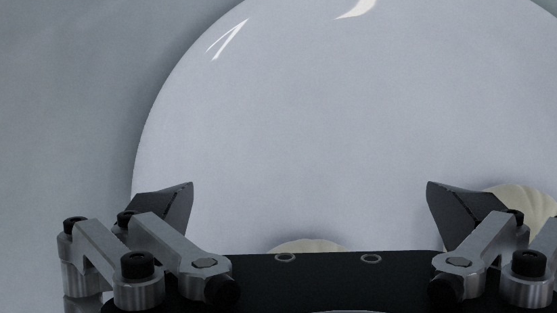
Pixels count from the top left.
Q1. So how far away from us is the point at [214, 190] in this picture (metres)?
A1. 0.383m

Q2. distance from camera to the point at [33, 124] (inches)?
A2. 16.0in

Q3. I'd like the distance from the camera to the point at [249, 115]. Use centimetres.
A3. 39.9cm

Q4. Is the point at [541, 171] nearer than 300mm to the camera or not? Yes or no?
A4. no

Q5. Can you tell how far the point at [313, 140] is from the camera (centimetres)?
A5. 39.3cm

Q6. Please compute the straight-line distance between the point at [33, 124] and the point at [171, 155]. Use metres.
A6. 0.099m

